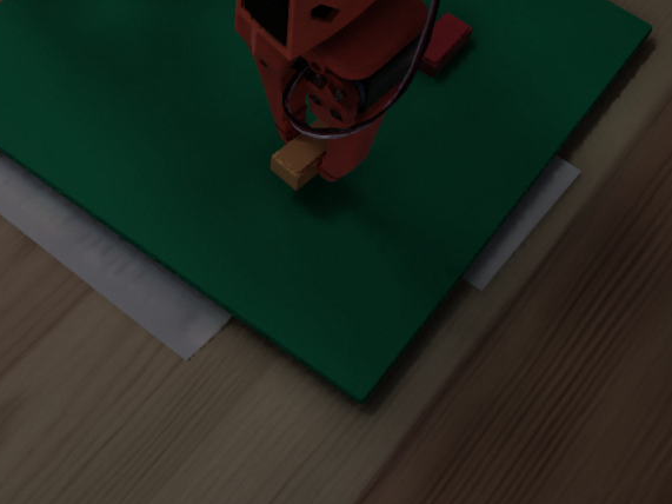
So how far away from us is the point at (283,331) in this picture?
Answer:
I'd estimate 51.5 cm.
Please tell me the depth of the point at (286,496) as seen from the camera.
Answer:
It's about 49.0 cm away.
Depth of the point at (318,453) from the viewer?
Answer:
The camera is 50.0 cm from the point at (318,453).
